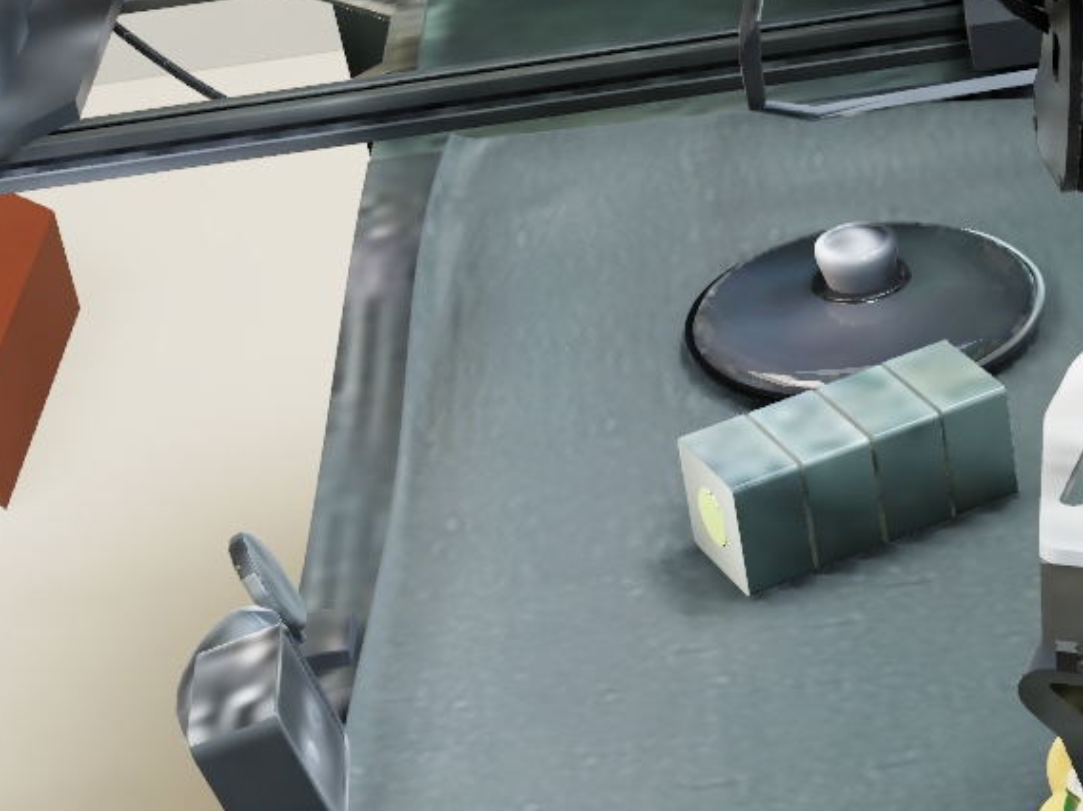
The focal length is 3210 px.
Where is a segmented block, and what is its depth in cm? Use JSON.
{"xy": [758, 474], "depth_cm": 91.9}
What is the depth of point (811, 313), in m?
1.039
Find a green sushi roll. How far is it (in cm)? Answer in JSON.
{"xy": [914, 423], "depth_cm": 93.0}
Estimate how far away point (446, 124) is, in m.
1.253
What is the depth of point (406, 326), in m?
1.118
